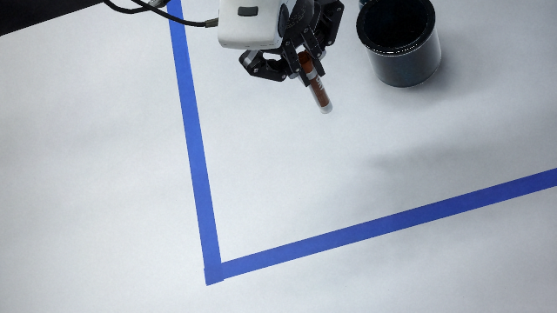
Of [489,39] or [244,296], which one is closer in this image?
[244,296]

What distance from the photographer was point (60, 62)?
158.4 cm

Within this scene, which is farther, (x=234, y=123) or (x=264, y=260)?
(x=234, y=123)

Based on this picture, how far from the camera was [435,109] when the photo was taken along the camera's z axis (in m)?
1.368

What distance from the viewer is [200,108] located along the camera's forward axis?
4.829 feet

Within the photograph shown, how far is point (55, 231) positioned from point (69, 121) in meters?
0.180

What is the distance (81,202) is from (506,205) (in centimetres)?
58.6

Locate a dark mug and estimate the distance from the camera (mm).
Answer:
(405, 55), 1324 mm

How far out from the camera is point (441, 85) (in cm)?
138.3

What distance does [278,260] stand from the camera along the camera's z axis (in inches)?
52.10

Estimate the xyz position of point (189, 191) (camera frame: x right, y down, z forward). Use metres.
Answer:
(-0.122, 0.048, 1.409)

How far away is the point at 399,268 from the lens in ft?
4.179

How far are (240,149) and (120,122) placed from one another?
0.198m

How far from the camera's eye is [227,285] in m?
1.325

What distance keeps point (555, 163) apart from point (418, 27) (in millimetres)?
272

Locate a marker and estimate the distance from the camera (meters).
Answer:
(324, 103), 1.275 meters

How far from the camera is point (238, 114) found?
1449 millimetres

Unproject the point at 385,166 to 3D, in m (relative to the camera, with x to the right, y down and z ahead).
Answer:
(0.141, 0.013, 1.347)

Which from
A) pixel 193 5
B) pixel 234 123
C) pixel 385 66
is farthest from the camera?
pixel 193 5
